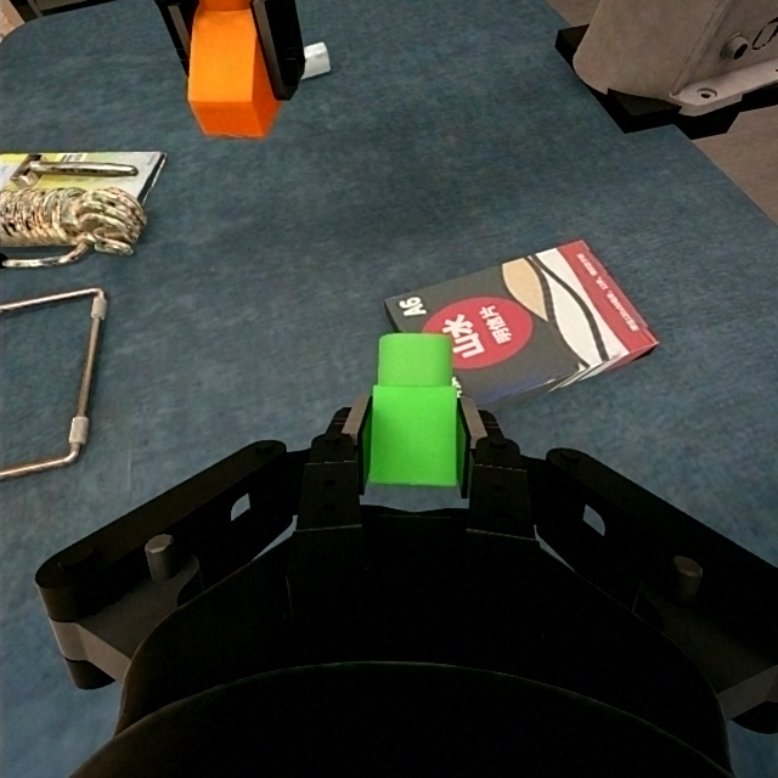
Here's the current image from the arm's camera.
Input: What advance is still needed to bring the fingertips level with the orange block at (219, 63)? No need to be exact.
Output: 3 inches.
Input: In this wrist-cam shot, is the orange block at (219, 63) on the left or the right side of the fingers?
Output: Left.
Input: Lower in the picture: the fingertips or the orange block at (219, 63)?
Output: The fingertips.
